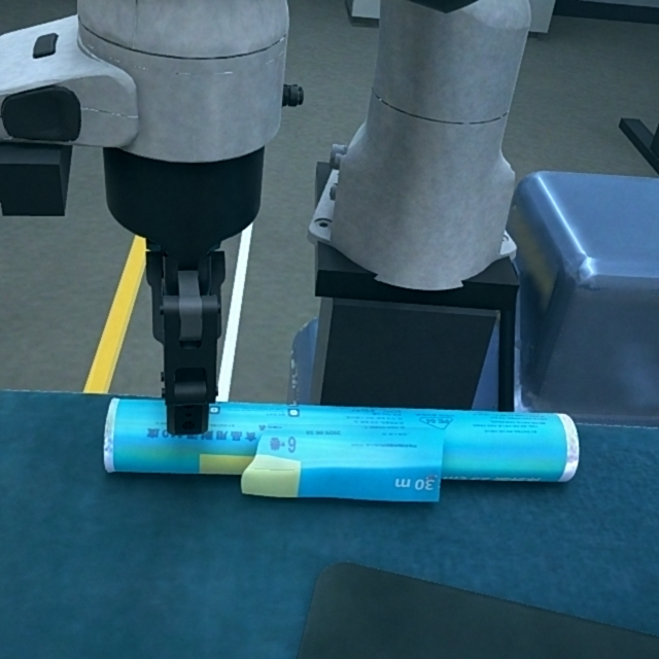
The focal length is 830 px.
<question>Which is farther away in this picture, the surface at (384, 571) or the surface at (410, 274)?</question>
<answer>the surface at (410, 274)</answer>
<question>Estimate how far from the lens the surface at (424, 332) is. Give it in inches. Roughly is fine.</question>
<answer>28 inches</answer>
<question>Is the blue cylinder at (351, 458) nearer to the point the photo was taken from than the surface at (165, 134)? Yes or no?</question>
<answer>no</answer>
